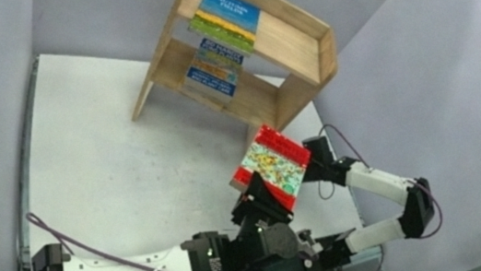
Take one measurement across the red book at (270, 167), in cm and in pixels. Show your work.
Real size: about 13.0 cm
Opposite edges: (246, 154), (300, 184)
Size in the image = sqrt((300 - 246)^2 + (184 - 154)^2) = 62 px
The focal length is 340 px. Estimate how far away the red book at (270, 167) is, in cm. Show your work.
Depth = focal length * real size / size in the image = 340 * 13.0 / 62 = 71.3 cm
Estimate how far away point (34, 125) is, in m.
0.86
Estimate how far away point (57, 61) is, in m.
1.01
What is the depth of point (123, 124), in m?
1.00
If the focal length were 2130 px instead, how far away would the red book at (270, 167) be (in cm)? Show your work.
Depth = focal length * real size / size in the image = 2130 * 13.0 / 62 = 446.6 cm
